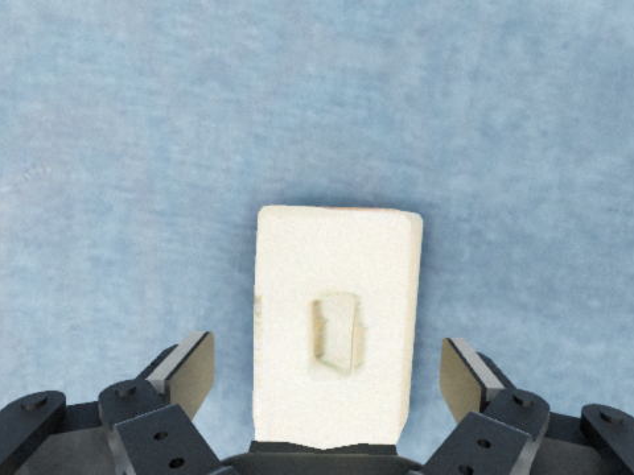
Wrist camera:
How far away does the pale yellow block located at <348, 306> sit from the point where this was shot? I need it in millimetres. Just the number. 175
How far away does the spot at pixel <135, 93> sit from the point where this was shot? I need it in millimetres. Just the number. 179
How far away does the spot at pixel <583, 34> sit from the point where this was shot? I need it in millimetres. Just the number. 163
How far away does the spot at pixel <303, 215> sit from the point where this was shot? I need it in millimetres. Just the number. 156
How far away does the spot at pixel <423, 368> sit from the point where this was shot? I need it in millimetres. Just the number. 192
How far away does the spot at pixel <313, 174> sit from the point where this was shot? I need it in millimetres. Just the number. 180
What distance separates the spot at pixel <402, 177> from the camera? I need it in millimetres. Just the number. 178
